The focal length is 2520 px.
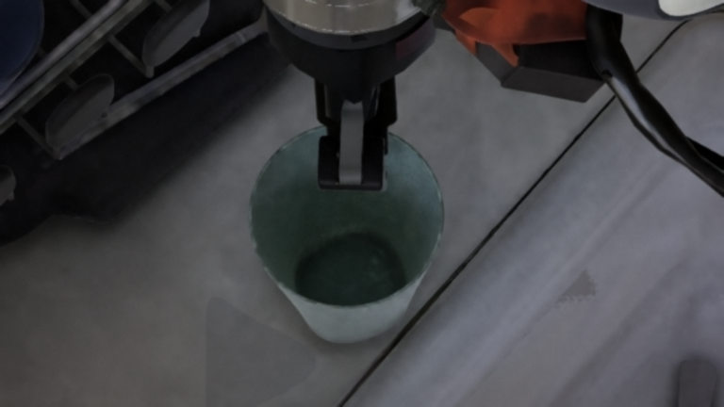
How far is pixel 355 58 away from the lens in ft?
3.295

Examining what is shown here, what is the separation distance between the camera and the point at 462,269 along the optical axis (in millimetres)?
1262

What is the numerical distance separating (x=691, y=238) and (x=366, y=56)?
0.425 m

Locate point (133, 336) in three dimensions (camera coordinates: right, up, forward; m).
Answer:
(-0.114, -0.066, 1.256)

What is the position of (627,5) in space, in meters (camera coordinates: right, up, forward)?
(0.092, 0.069, 0.873)

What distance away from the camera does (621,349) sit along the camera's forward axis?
1.416 meters

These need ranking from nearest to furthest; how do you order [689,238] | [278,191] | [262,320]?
[278,191] < [262,320] < [689,238]

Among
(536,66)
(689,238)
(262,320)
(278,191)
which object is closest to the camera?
(536,66)

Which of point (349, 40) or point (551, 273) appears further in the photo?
point (551, 273)

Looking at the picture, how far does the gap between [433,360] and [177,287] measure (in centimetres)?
13.5

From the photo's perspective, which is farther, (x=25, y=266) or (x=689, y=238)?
(x=689, y=238)

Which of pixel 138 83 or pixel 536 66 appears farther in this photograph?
pixel 138 83

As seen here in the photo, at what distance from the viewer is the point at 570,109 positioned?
1.289 m

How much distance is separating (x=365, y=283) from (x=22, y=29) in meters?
0.214

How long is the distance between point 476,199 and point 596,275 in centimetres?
7.6

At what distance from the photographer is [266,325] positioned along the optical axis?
125.7 cm

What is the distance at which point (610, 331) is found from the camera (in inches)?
54.90

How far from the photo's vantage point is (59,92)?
1.271 m

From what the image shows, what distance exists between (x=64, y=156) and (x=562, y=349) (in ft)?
0.930

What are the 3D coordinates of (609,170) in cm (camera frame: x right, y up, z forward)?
(12.4, 1.7, 126.0)

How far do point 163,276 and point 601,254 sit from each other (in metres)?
0.222

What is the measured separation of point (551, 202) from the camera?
1.257 meters

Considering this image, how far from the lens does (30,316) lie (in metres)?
1.259
